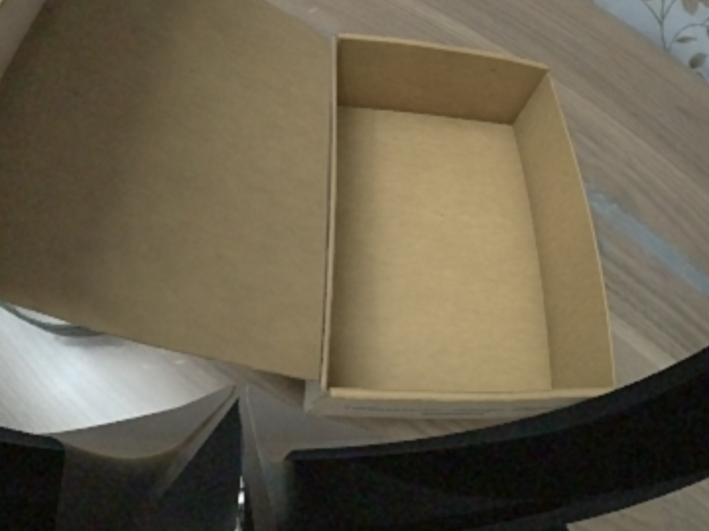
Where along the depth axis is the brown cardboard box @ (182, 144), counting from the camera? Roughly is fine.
Approximately 17 centimetres.

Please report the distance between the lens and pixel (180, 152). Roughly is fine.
Approximately 17 centimetres.

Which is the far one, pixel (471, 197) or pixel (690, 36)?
Pixel (690, 36).

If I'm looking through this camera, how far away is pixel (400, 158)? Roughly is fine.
Approximately 31 centimetres.

